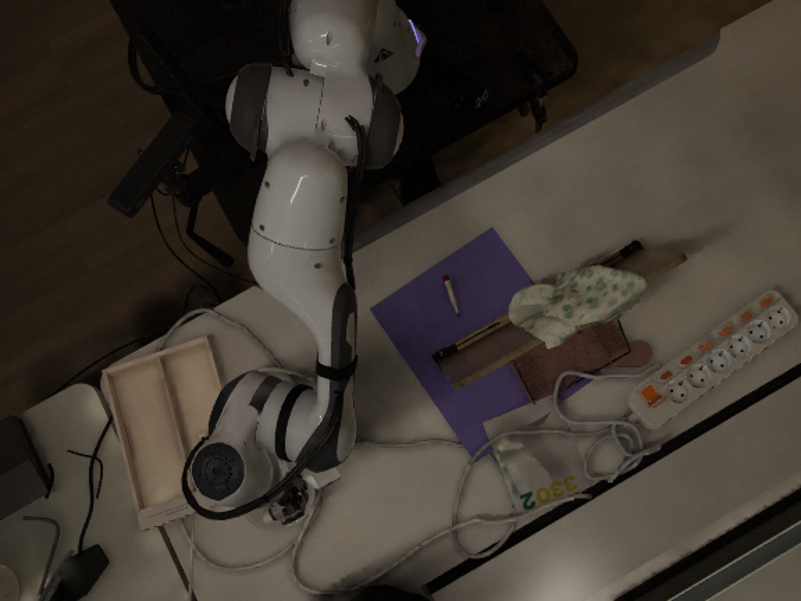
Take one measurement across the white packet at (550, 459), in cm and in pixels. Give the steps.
Physical size ≈ 13.0 cm
Opposite edges: (504, 478), (578, 449)
Size in pixels = √((578 - 504)² + (478 - 449)²) = 79 px
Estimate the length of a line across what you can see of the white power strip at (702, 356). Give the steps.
Physical size ≈ 7.5 cm
Opposite edges: (693, 343), (721, 381)
Size in pixels = √((721 - 693)² + (381 - 343)²) = 47 px
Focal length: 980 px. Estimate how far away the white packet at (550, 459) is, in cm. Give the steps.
Distance = focal length · physical size / size in pixels = 980 · 13.0 / 79 = 161.3 cm
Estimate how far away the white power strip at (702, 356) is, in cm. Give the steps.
Distance = focal length · physical size / size in pixels = 980 · 7.5 / 47 = 156.4 cm
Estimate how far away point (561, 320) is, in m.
1.413
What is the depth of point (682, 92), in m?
1.769
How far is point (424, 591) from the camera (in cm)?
157.0
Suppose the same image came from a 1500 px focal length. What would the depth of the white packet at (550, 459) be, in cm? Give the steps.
Distance = focal length · physical size / size in pixels = 1500 · 13.0 / 79 = 246.8 cm
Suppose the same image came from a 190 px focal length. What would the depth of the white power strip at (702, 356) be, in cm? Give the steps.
Distance = focal length · physical size / size in pixels = 190 · 7.5 / 47 = 30.3 cm
